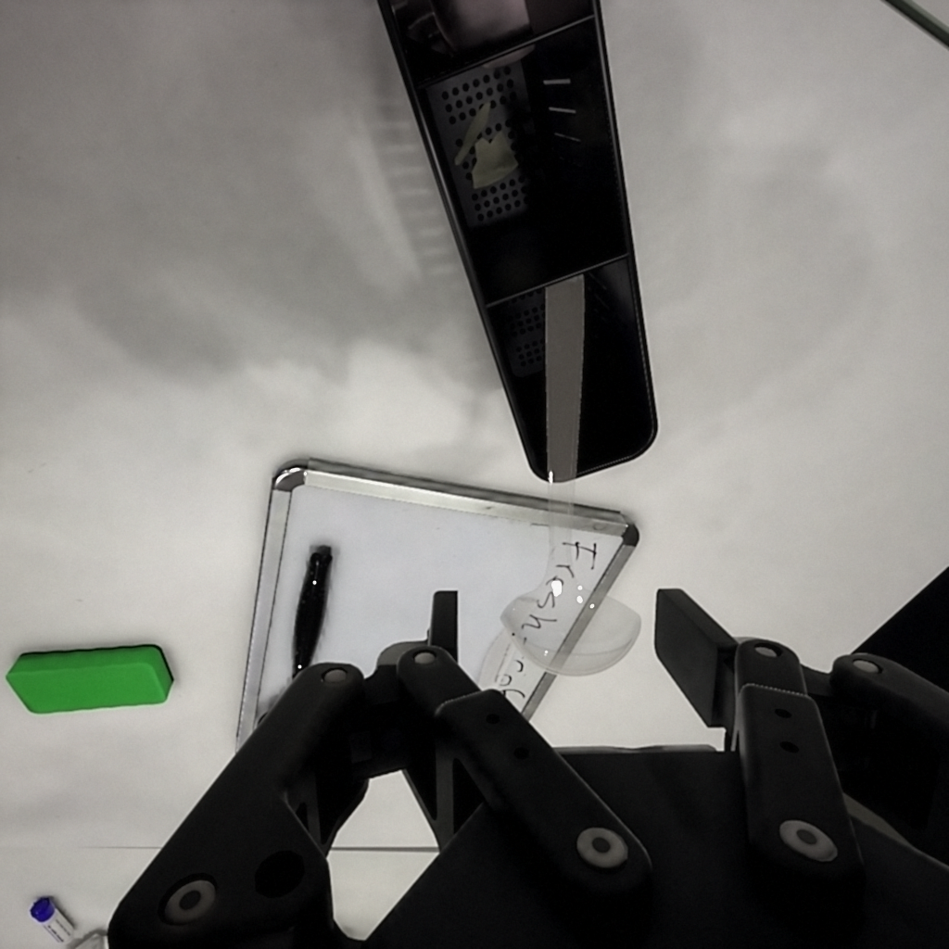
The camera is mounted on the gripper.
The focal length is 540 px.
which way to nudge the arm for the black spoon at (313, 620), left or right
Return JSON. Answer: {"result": "left"}
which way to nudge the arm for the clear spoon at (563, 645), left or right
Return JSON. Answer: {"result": "right"}
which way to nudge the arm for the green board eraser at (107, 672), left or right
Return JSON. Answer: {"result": "left"}
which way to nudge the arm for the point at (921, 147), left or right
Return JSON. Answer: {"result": "right"}
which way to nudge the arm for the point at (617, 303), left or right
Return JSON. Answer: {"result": "right"}
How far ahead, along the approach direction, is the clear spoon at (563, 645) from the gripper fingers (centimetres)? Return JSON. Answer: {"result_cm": 7.5}
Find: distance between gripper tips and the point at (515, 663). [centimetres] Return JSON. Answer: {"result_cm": 36.3}
